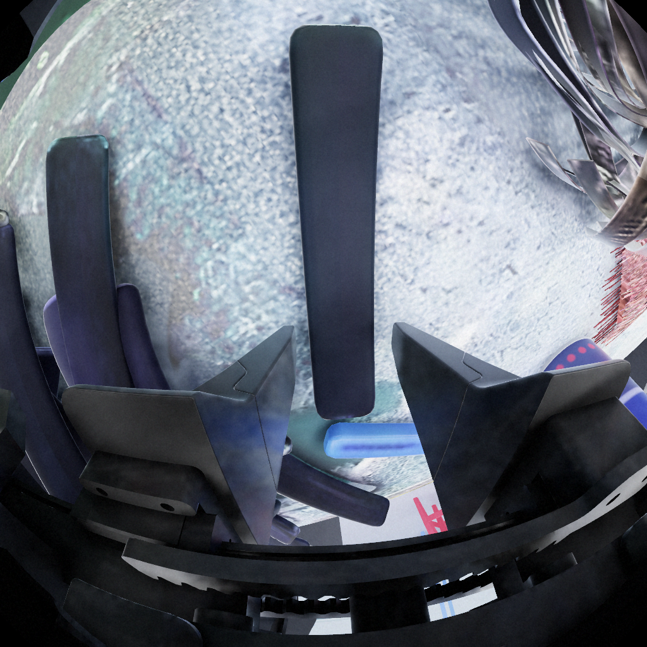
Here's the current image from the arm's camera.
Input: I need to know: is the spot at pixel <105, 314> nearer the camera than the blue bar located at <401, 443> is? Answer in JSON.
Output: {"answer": true}
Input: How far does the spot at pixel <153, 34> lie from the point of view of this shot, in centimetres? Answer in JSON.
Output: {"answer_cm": 5.6}
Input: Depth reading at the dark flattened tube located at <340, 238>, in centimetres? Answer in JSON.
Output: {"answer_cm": 9.7}
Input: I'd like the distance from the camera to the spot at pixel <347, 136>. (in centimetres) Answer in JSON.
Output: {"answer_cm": 7.6}
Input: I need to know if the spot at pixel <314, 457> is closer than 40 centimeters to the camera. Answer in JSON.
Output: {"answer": true}
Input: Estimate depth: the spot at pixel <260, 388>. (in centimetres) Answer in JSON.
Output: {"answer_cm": 6.2}
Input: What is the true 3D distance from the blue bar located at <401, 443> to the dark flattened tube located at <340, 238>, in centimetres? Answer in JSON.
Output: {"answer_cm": 12.0}
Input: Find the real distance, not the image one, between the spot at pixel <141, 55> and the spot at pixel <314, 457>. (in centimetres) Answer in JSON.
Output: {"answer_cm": 21.9}
